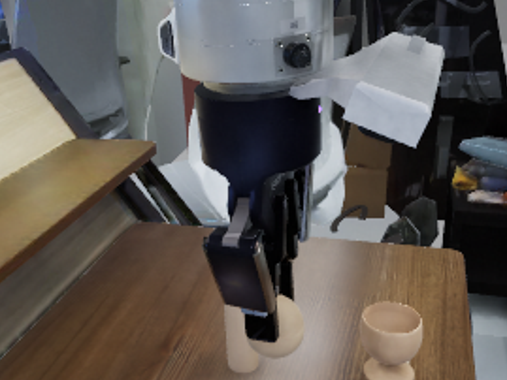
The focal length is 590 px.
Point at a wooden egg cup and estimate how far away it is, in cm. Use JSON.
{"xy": [396, 326], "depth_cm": 49.7}
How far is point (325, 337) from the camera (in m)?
0.600
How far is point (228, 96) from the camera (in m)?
0.331
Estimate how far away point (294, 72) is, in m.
0.308
